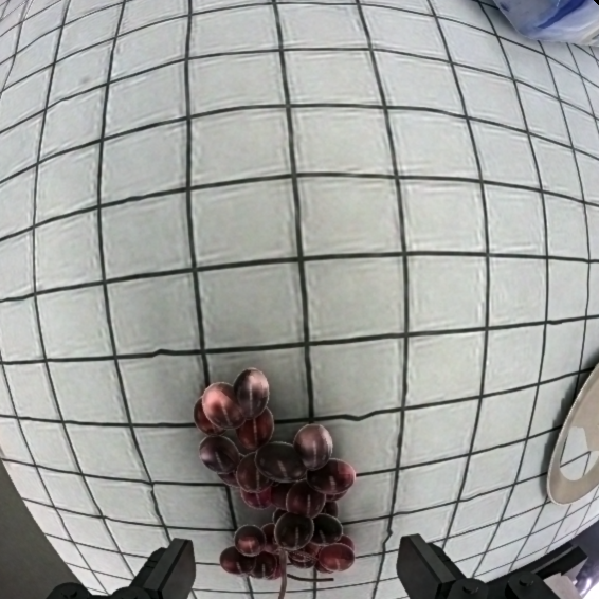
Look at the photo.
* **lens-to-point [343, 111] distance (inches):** 5.2
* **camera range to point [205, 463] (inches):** 4.8
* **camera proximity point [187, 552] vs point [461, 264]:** point [187, 552]
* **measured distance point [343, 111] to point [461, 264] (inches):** 3.6
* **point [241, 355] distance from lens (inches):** 5.5
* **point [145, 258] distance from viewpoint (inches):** 5.2
